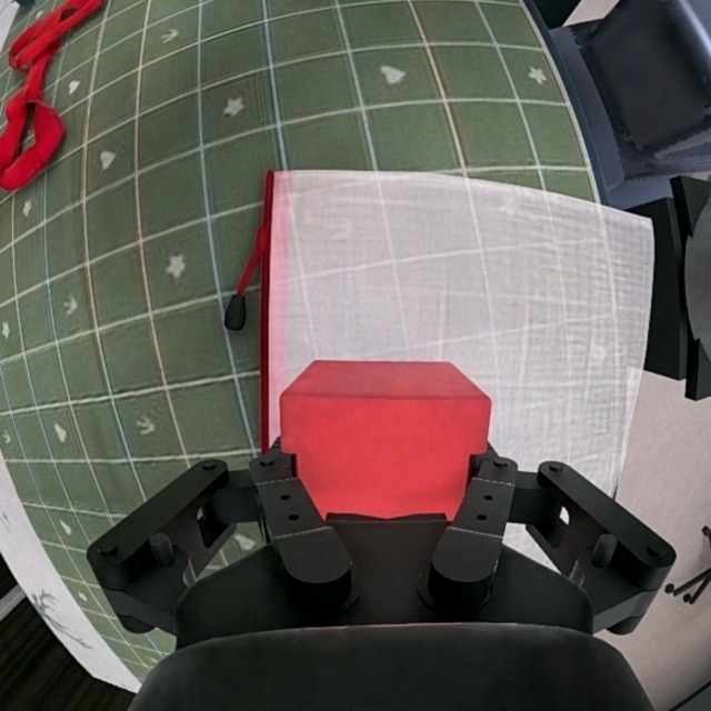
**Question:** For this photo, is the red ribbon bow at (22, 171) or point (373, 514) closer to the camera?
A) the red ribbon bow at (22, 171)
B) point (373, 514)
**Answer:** B) point (373, 514)

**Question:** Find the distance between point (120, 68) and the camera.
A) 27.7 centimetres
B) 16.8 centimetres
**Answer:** B) 16.8 centimetres

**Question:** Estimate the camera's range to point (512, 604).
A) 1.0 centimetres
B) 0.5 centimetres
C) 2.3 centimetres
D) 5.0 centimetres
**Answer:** D) 5.0 centimetres

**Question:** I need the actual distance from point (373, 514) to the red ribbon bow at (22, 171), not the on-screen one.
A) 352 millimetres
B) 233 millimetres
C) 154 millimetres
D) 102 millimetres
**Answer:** A) 352 millimetres

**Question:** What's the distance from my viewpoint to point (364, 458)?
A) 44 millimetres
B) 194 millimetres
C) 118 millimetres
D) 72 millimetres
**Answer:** C) 118 millimetres

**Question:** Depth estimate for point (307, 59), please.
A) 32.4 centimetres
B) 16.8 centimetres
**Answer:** B) 16.8 centimetres

